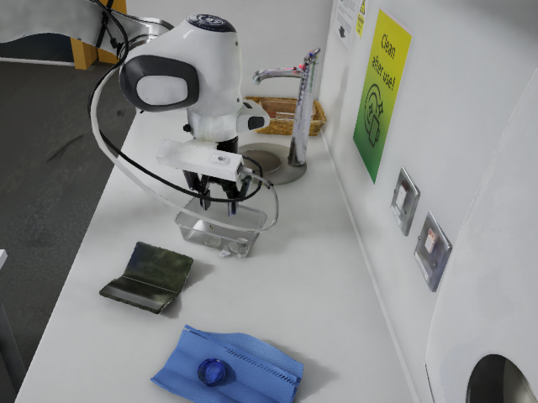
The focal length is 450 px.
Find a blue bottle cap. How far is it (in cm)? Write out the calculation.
Pixel: (215, 372)
Endpoints: (211, 358), (211, 387)
Span in the image = 387 − 358 = 29 px
Physical span ≈ 4.2 cm
Distance = focal length × physical span / span in the image = 450 × 4.2 / 29 = 65.2 cm
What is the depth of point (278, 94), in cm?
143.8
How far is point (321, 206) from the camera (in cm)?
107.5
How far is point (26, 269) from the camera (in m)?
2.054
